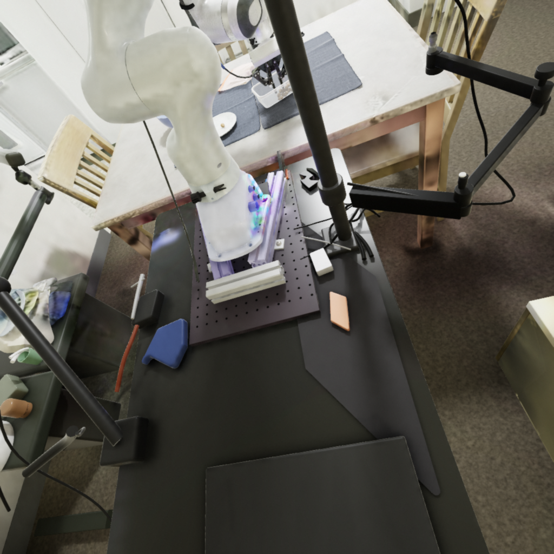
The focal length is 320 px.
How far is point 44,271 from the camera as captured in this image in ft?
5.898

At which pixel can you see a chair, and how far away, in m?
(57,172), 1.177 m

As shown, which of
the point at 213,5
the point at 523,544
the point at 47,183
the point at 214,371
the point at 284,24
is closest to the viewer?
the point at 284,24

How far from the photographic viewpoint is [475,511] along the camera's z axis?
95.6 centimetres

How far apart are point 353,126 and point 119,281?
5.832 ft

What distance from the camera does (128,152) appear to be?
1.284 metres

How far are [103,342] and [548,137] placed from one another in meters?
2.398

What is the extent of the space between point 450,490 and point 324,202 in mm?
496

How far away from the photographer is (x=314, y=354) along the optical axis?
2.002 feet

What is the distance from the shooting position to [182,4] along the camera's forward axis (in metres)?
0.796

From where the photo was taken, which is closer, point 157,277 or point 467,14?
point 157,277

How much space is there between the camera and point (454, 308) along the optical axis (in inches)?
50.08

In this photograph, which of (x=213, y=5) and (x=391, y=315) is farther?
(x=213, y=5)

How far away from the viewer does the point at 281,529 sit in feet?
1.545

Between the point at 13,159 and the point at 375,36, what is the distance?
1144mm

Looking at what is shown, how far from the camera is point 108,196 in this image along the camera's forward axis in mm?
1160

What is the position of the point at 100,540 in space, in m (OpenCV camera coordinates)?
(-0.720, 1.075, 1.291)

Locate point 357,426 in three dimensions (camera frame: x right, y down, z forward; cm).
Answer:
(13.4, 24.8, 52.5)
